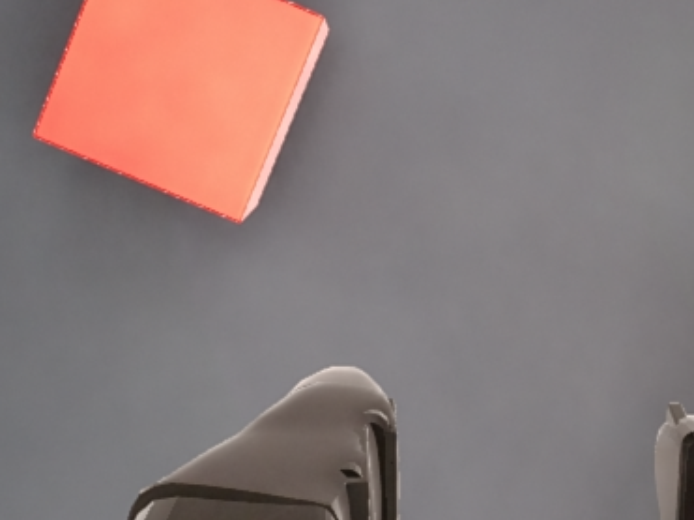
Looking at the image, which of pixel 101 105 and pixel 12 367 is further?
pixel 12 367

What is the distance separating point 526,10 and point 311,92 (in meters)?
0.04

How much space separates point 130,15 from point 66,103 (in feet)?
0.05

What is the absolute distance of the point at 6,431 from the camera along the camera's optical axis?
0.22m

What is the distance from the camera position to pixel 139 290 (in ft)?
0.72

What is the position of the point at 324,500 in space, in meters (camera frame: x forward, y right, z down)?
(0.083, -0.001, 0.014)

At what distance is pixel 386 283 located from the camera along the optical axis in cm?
22.0

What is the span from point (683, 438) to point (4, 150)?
146mm

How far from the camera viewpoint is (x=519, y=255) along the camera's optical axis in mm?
220

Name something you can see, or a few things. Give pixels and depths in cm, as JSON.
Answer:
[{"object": "red cube", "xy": [208, 72], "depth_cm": 18.8}]

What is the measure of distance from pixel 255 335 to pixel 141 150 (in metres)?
0.04

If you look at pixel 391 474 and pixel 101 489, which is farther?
pixel 101 489

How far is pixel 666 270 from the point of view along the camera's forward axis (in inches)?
8.65

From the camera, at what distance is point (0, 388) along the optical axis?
223 millimetres

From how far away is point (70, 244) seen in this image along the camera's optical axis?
0.22 m

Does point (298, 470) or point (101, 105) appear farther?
point (101, 105)

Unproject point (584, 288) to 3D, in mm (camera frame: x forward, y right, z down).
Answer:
(220, 38, 5)

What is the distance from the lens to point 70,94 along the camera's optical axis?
0.617 ft
